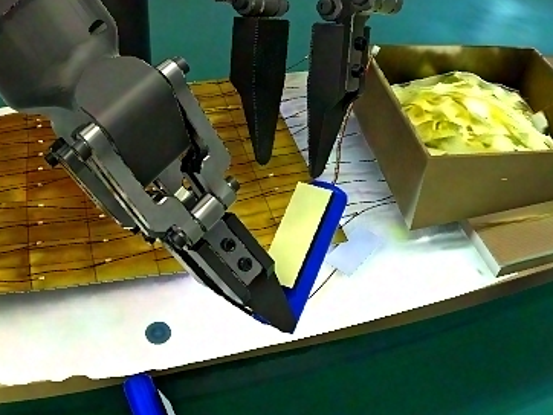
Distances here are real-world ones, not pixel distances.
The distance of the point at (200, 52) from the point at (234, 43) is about 1.911 metres.
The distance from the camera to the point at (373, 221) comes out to 0.424 metres.
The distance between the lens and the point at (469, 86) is 0.491 metres.
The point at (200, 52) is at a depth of 2.025 metres.
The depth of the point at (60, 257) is 0.367 metres.
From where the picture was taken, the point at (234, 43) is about 0.208 metres away.
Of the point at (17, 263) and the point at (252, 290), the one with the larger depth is the point at (17, 263).
